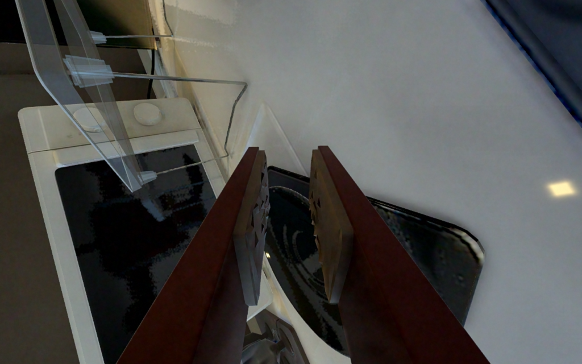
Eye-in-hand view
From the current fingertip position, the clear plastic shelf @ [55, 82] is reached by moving 14.5 cm left, 2.7 cm up and 7.9 cm forward.
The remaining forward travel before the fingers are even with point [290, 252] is 8.4 cm.
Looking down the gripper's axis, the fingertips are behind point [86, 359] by 3.6 cm.
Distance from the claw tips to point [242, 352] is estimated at 42.3 cm.
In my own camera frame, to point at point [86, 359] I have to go down.
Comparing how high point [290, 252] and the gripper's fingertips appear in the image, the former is lower.
